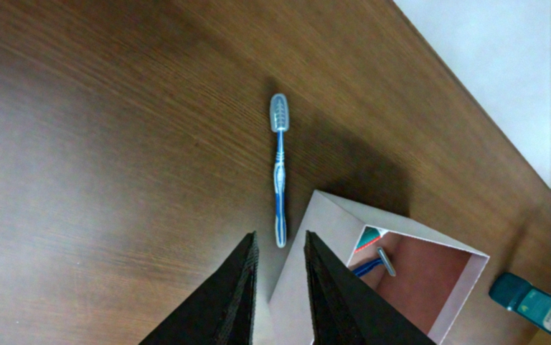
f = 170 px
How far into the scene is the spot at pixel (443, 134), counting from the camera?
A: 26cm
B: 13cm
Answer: A: 26cm
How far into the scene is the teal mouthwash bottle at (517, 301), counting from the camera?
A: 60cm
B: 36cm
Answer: B: 36cm
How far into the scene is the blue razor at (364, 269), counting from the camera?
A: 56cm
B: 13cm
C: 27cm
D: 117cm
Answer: C: 27cm
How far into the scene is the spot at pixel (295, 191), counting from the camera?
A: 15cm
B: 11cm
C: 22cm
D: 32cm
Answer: C: 22cm
